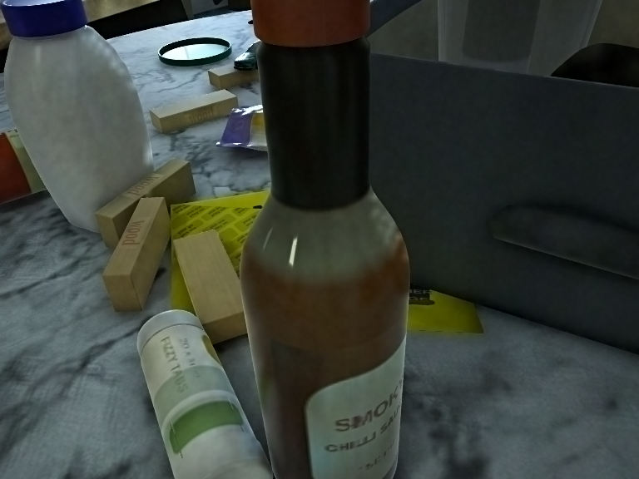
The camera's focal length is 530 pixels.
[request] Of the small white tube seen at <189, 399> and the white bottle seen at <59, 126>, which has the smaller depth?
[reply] The small white tube
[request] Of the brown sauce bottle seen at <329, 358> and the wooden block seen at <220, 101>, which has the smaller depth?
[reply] The brown sauce bottle
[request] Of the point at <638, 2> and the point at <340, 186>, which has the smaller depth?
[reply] The point at <340, 186>
